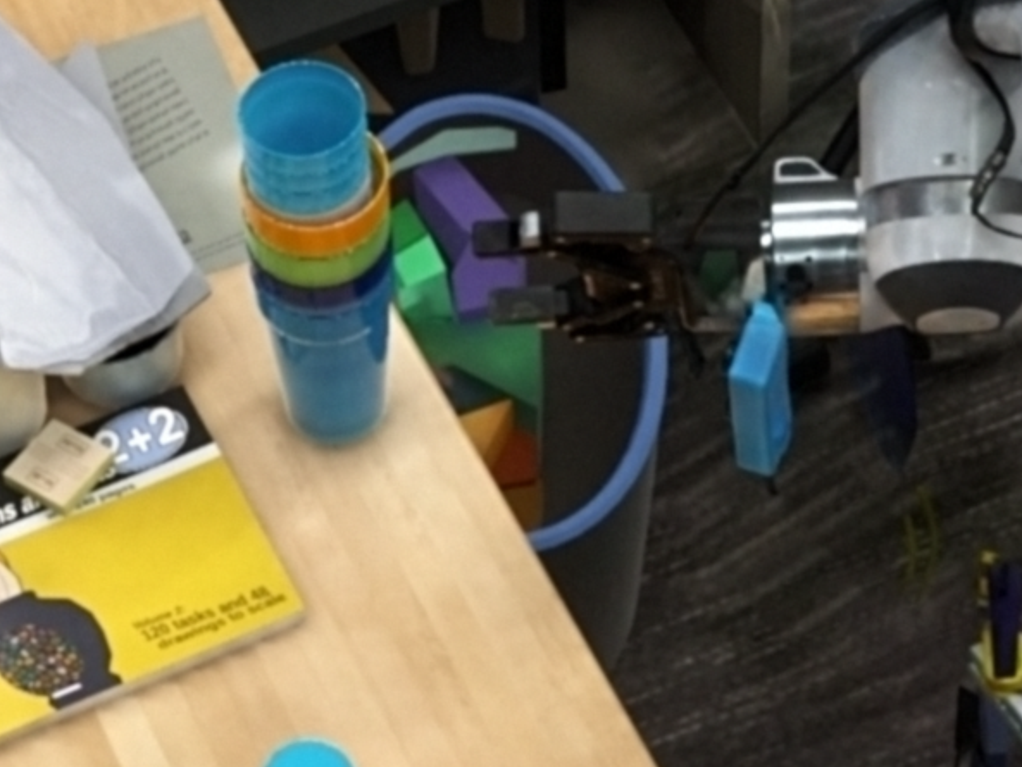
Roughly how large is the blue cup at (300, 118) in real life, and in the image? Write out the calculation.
True span ≈ 7.6 cm
Endpoints: (237, 118), (364, 118)
Span in pixels = 364 - 237 = 127 px
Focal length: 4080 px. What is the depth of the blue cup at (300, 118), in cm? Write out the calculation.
Distance = focal length · true span / span in pixels = 4080 · 7.6 / 127 = 244.2 cm
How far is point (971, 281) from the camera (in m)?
2.159
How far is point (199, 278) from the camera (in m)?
2.566
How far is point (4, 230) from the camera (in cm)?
254.3
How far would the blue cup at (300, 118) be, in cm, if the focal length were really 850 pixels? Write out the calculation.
Distance = focal length · true span / span in pixels = 850 · 7.6 / 127 = 50.9 cm
